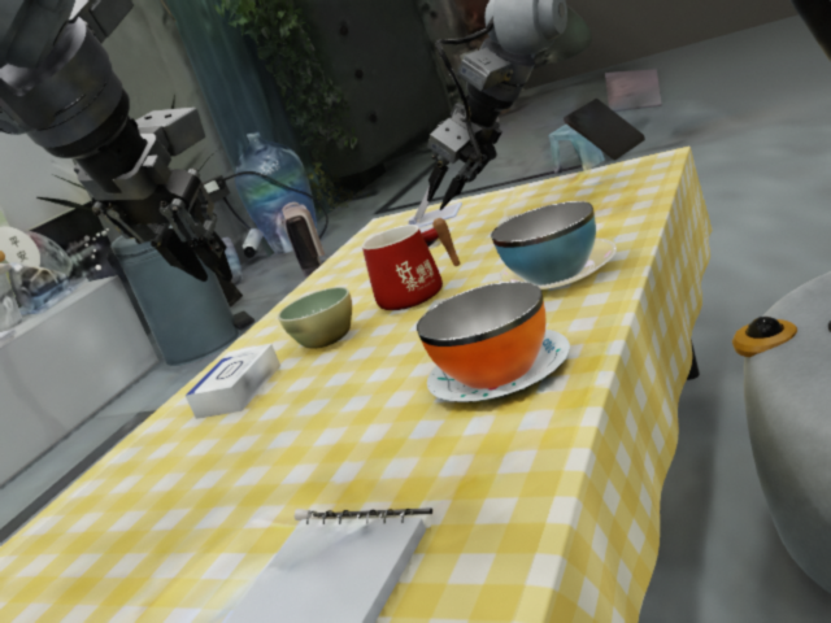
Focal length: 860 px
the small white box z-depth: 964 mm
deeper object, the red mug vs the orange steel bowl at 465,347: the red mug
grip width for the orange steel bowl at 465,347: 111 mm
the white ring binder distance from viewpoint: 583 mm
